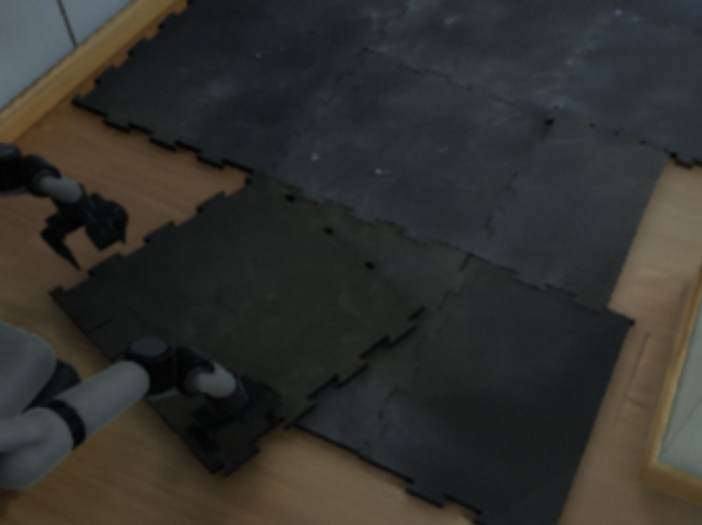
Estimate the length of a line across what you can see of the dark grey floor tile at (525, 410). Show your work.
Actual size ≈ 32.0 cm
Edge pixels: (418, 367), (590, 437)
Size in the image = √((590 − 418)² + (437 − 367)²) = 186 px
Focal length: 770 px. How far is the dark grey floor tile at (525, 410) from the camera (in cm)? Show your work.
Depth = focal length × actual size ÷ size in the image = 770 × 32.0 ÷ 186 = 132.5 cm
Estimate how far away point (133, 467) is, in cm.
124.8
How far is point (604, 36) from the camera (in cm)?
197.2
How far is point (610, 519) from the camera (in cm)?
125.0
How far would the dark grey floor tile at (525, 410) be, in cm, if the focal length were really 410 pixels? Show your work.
Depth = focal length × actual size ÷ size in the image = 410 × 32.0 ÷ 186 = 70.5 cm
